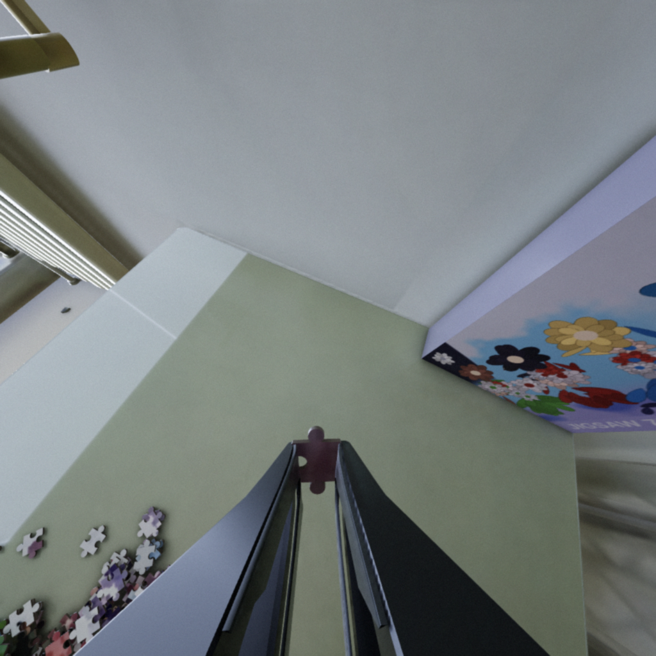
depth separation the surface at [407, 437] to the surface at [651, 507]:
3.5 in.
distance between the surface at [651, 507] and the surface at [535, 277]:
24.0 in.
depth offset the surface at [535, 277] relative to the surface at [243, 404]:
-5.1 in.
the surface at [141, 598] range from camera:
1.2 in.
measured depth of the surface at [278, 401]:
13.1 in.
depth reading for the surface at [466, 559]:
10.8 in.
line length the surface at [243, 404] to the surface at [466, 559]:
13.6 in.
